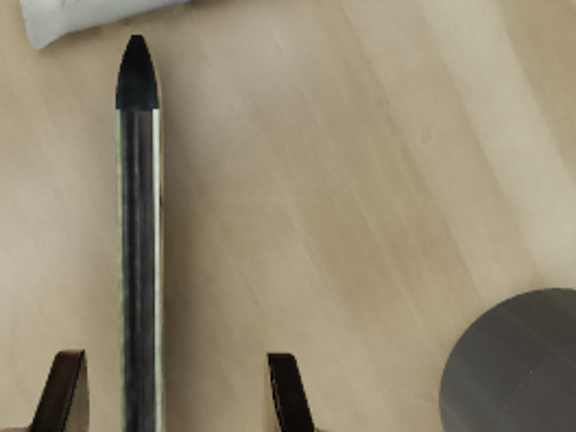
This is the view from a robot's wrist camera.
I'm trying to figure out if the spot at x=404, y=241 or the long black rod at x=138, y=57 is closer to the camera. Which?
The long black rod at x=138, y=57.
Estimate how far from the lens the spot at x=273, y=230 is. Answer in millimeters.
267 millimeters.
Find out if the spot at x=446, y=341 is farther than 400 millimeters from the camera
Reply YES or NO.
NO.
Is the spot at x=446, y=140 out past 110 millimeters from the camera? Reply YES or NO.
YES.
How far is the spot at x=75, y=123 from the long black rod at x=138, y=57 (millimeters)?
56 millimeters.
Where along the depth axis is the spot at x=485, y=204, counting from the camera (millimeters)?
279 millimeters.
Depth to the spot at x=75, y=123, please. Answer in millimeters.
245 millimeters.
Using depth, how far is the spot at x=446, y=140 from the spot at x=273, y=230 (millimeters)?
77 millimeters.
